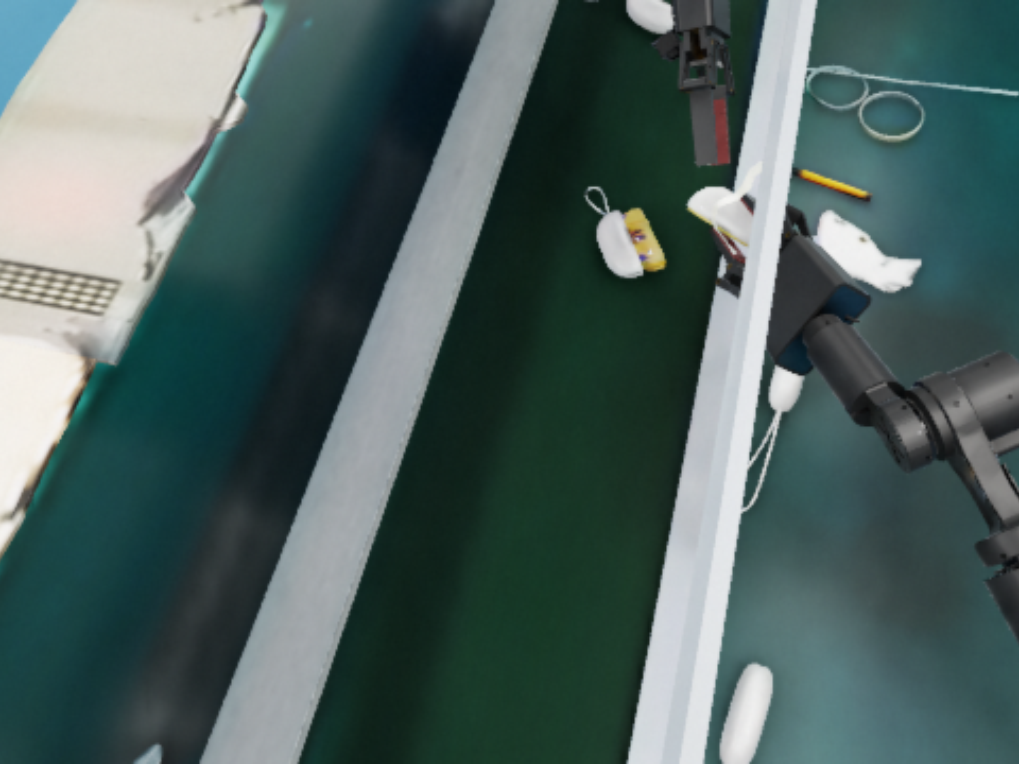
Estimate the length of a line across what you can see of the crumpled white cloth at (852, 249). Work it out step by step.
Physical size ≈ 12.3 cm
Edge pixels: (817, 230), (911, 282)
Size in pixels = √((911 - 817)² + (282 - 230)²) = 107 px
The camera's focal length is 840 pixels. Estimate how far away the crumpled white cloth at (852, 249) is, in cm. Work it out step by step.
Depth = focal length · physical size / size in pixels = 840 · 12.3 / 107 = 96.6 cm
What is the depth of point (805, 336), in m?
0.741
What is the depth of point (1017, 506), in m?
0.592
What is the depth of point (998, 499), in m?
0.597
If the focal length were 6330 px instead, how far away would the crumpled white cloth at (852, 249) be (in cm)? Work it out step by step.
Depth = focal length · physical size / size in pixels = 6330 · 12.3 / 107 = 727.7 cm
